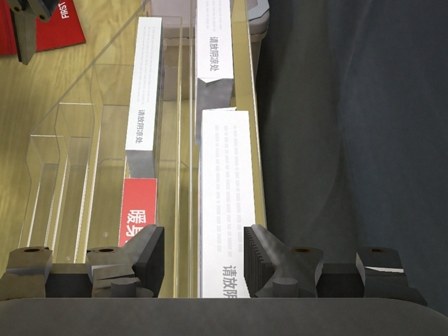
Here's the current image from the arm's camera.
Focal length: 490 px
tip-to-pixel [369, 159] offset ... 0.080 m right, 0.036 m up, 0.040 m forward
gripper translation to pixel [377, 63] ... 0.077 m right, 0.079 m up, 0.020 m forward
